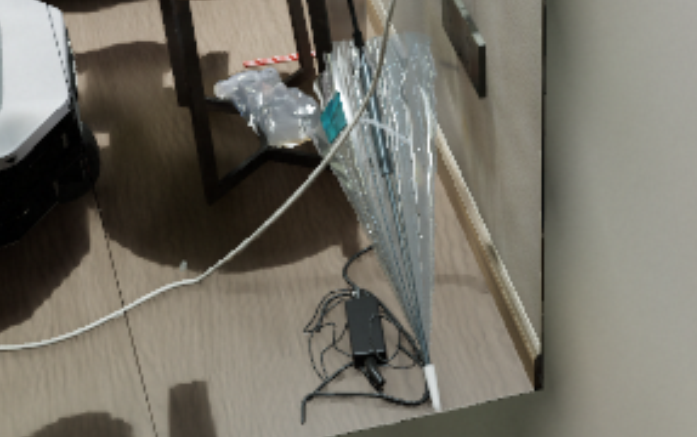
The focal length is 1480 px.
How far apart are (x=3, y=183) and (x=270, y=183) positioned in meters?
0.439

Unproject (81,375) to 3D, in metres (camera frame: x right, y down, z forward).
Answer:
(-0.361, 0.212, 1.991)

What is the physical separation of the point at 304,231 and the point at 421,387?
352mm

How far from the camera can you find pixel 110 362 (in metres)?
2.003

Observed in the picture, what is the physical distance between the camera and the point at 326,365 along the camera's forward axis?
196.9cm

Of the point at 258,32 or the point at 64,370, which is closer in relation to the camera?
the point at 64,370

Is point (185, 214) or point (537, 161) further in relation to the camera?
point (185, 214)

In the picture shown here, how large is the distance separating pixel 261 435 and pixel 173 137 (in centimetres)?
65.2

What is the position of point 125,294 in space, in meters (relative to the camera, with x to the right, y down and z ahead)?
(-0.319, 0.109, 2.101)

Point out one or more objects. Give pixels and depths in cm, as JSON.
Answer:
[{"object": "clear plastic bag", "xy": [246, 93], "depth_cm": 237.3}, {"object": "black power adapter", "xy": [353, 314], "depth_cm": 199.7}, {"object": "transparent umbrella", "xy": [375, 168], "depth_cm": 200.4}, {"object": "wall socket plate", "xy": [477, 69], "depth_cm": 184.7}]

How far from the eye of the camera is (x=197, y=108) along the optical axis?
2110mm

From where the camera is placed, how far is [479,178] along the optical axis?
201.5 cm

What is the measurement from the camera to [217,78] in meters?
2.476

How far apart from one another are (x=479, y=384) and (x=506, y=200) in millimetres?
243

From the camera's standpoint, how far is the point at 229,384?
6.420 feet

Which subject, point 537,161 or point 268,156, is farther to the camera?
point 268,156

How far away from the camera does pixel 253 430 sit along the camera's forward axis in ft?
6.214

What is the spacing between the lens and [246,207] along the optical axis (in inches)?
87.50
